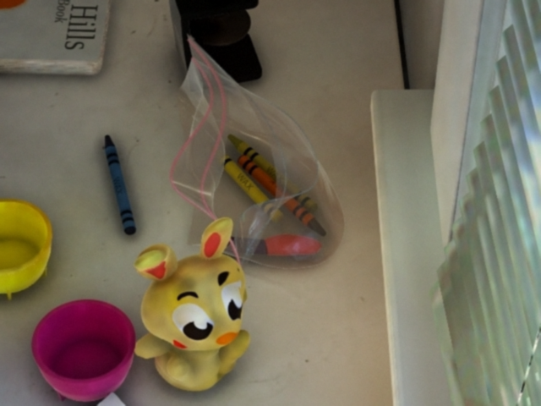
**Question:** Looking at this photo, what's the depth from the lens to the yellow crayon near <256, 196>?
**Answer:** Somewhere near 98.6 centimeters.

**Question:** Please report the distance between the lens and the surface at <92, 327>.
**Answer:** Close to 90.6 centimeters.

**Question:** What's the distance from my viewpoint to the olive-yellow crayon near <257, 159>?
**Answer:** The camera is 100.6 centimeters from the olive-yellow crayon near <257, 159>.

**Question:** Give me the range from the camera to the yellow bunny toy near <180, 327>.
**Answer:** 83.1 centimeters.

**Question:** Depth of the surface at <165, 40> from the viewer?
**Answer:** Its depth is about 109.2 centimeters.

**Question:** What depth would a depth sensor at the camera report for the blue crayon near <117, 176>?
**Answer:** It's about 99.5 centimeters away.

